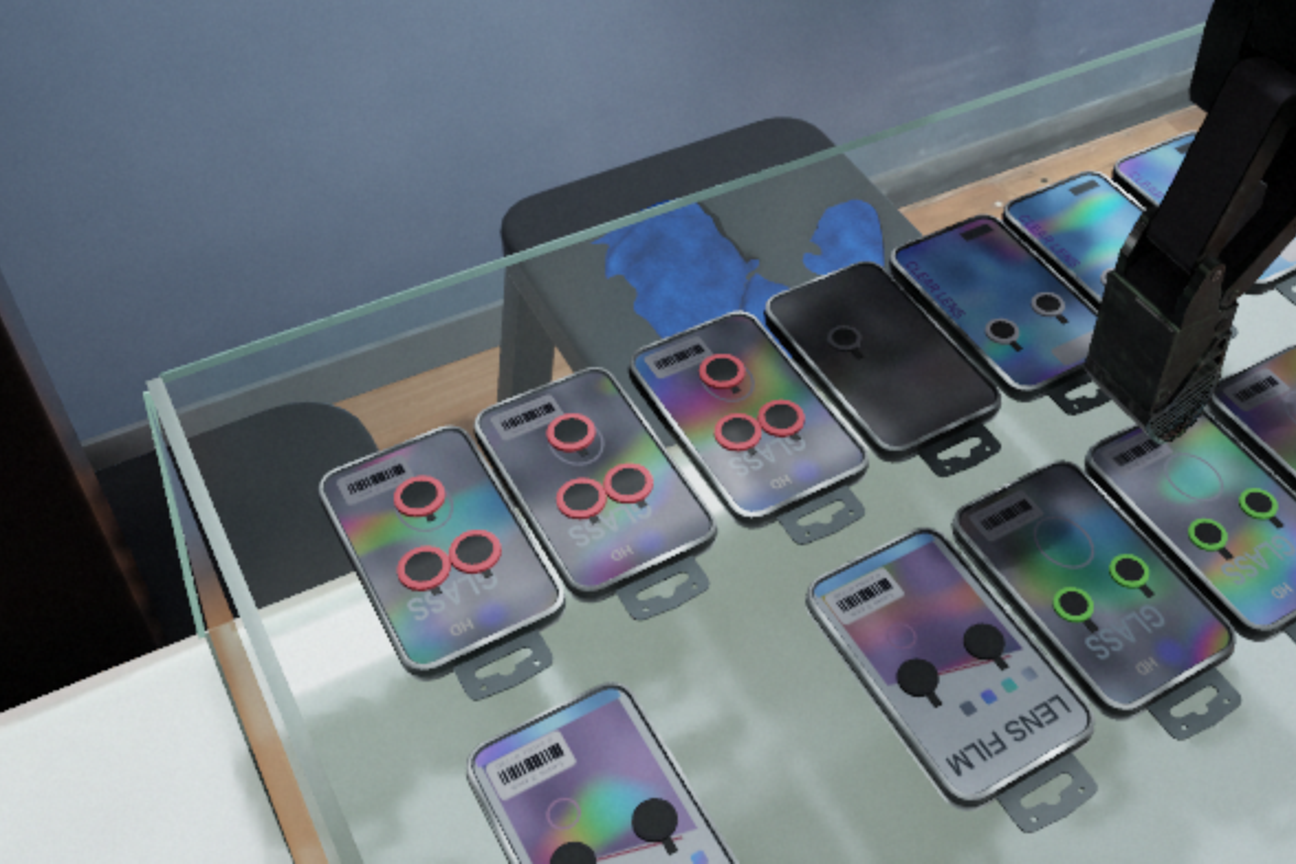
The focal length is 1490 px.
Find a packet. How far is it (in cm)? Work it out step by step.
Position in the image: (1088, 621)
Edge pixels: (1006, 483), (1213, 725)
Apparent span = sqrt((1213 - 1006)**2 + (725 - 483)**2) = 318 px
True span ~ 10.6 cm
Depth = focal length * true span / apparent span = 1490 * 10.6 / 318 = 49.7 cm
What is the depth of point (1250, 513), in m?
0.520
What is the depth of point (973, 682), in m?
0.468
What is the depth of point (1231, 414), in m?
0.552
